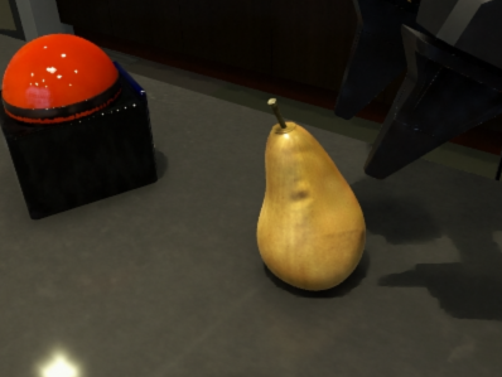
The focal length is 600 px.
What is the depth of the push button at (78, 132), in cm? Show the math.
Physical size ≈ 12.8 cm
Opposite edges: (48, 35), (100, 200)
Size in pixels = √((100 - 48)² + (200 - 35)²) = 173 px
Distance from the camera = focal length · physical size / size in pixels = 600 · 12.8 / 173 = 44.4 cm
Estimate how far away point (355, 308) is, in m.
0.353
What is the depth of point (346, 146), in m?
0.496
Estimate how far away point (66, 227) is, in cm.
45.0
